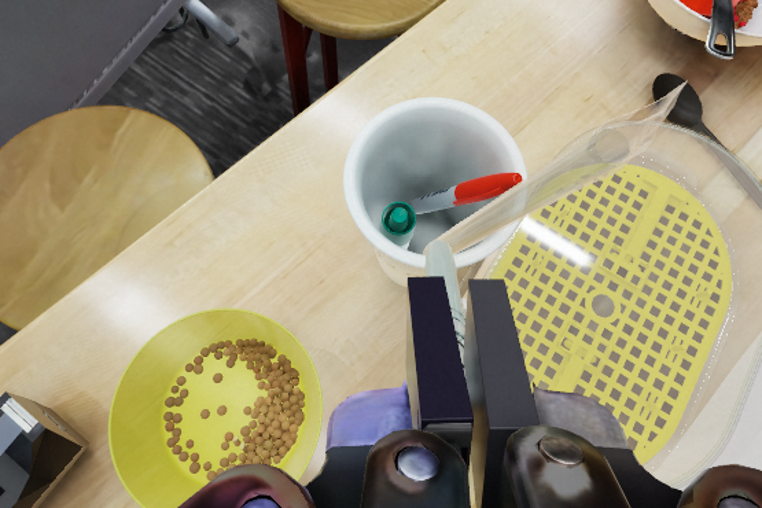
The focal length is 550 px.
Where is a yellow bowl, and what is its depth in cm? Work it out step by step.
Location: (128, 445)
Endpoints: (108, 435), (318, 376)
Apparent span = sqrt((318 - 108)^2 + (435 - 376)^2) = 218 px
Physical span: about 12.0 cm
Depth = focal length * physical span / apparent span = 550 * 12.0 / 218 = 30.3 cm
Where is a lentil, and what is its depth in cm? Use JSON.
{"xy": [273, 371], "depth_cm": 36.0}
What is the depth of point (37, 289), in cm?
68.6
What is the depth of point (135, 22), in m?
1.21
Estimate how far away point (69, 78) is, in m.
1.13
